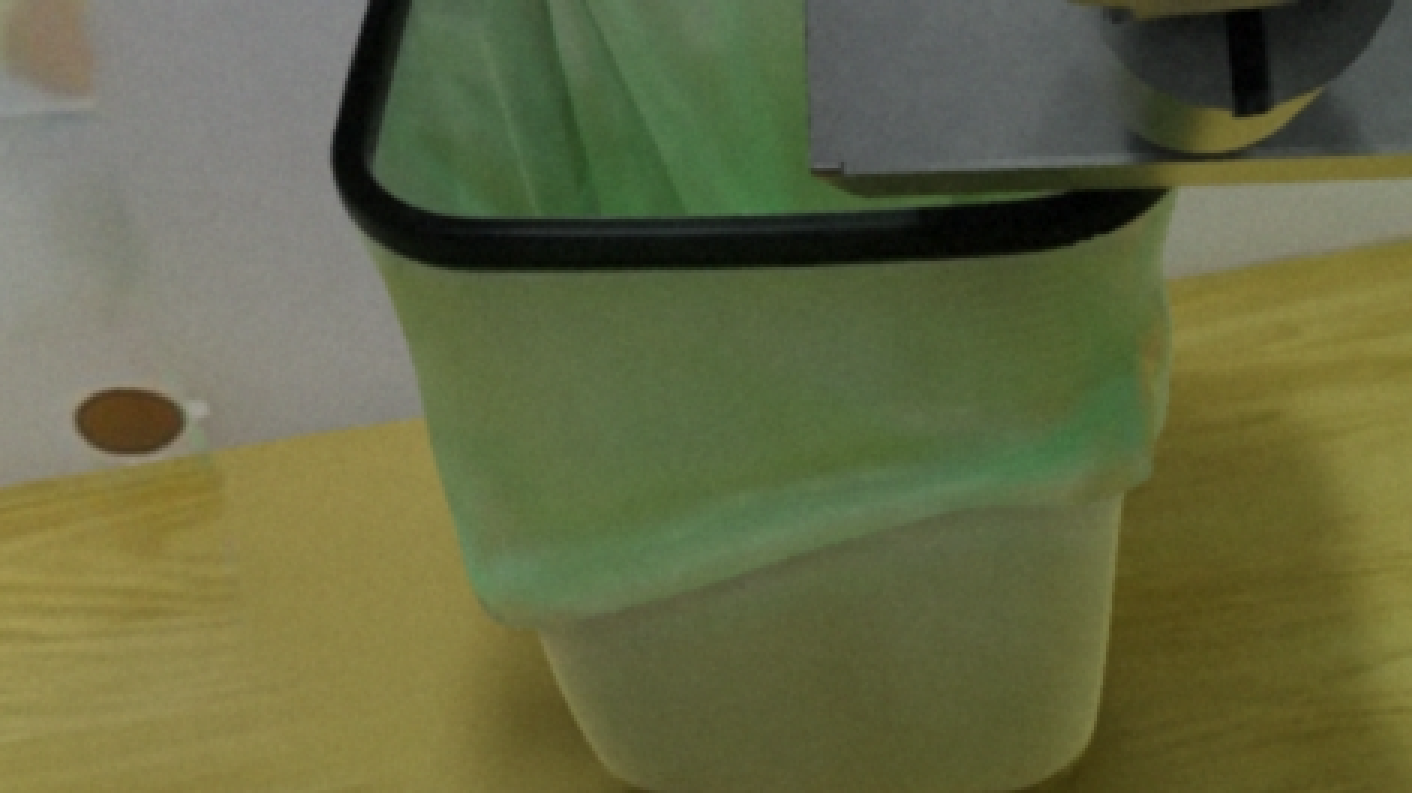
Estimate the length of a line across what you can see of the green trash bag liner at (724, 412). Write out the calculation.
Physical size: about 19.9 cm
Endpoints: (427, 426), (1168, 393)
Size in pixels = sqrt((1168 - 427)^2 + (426 - 393)^2) = 742 px
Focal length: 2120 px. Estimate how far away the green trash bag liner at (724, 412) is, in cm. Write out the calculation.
Depth = focal length * physical size / size in pixels = 2120 * 19.9 / 742 = 56.9 cm
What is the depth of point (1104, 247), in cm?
51.1
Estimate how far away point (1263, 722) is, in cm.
76.4
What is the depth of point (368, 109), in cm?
55.2
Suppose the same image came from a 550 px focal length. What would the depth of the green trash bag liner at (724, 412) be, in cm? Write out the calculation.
Depth = focal length * physical size / size in pixels = 550 * 19.9 / 742 = 14.8 cm
